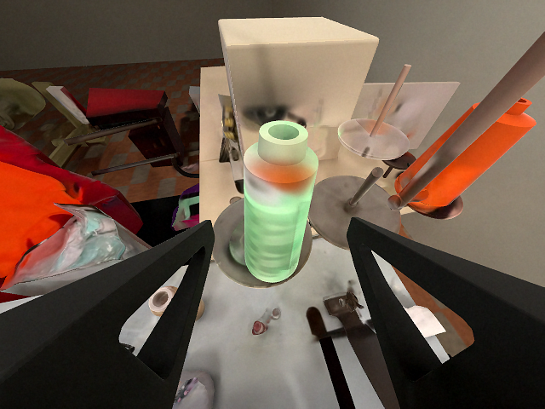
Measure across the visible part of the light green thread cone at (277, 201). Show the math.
True span ≈ 3.8 cm
Endpoints: (244, 201), (310, 201)
Span in the image = 310 − 244 = 66 px
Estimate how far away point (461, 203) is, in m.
0.27
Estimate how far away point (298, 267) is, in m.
0.17
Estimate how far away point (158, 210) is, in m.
0.81
